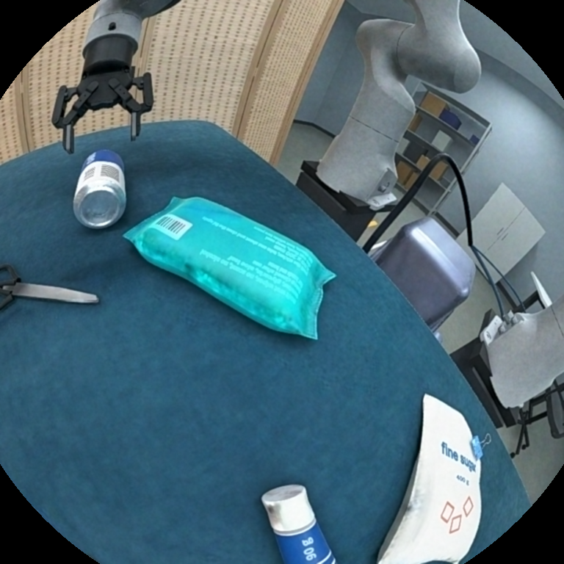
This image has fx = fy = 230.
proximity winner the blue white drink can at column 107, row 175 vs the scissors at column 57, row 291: the scissors
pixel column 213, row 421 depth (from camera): 0.144 metres
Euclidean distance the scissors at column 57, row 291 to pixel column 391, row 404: 0.346 metres
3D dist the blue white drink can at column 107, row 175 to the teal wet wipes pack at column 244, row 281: 0.197 metres
